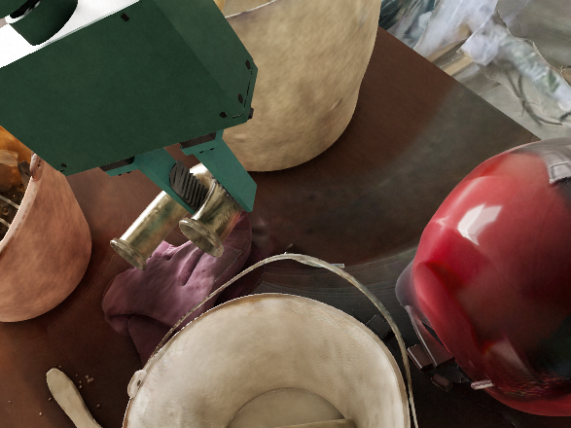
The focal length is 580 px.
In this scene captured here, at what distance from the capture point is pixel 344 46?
0.630 m

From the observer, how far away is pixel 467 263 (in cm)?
46.6

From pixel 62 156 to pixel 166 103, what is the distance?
0.322ft

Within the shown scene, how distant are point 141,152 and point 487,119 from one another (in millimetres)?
570

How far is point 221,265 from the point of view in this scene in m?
0.676

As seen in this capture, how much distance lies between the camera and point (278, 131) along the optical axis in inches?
26.82

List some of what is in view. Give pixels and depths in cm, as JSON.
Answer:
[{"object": "red helmet", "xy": [567, 310], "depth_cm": 42.1}]

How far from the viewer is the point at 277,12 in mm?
536

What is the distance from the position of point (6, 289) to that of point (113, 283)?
13.9cm

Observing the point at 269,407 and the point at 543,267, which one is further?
the point at 269,407

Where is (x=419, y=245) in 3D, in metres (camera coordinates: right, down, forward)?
(0.129, 0.032, 0.564)

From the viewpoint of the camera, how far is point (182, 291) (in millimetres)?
669

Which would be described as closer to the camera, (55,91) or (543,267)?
(55,91)

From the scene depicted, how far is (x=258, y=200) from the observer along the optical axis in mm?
768

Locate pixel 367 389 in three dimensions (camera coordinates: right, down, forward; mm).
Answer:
(76, 163, 527)

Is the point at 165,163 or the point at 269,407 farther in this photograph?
the point at 269,407

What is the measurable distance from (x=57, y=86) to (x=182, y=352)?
26.6 cm

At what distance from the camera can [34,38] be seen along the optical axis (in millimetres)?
302
